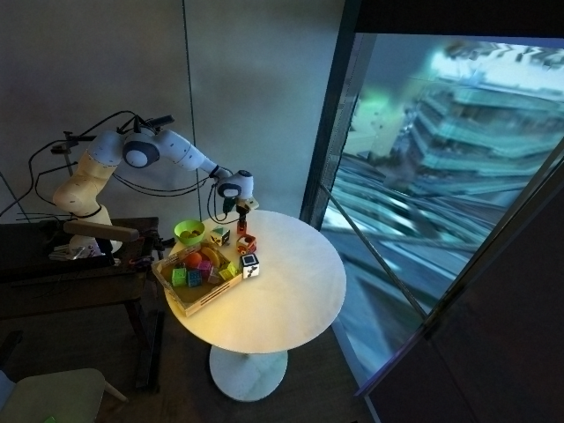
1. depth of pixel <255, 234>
141 centimetres
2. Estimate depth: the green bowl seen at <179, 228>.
128 centimetres
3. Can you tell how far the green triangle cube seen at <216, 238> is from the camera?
126 centimetres
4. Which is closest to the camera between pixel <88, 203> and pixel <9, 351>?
Pixel <88, 203>
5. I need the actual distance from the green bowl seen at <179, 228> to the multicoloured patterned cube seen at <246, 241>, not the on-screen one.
38 centimetres
